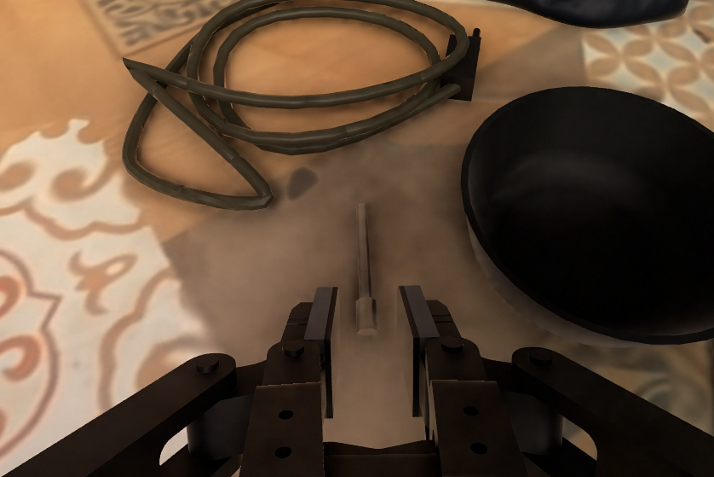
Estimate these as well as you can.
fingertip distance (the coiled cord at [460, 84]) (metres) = 0.14
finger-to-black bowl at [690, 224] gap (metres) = 0.13
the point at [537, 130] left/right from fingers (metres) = right by 0.07
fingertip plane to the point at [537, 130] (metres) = 0.06
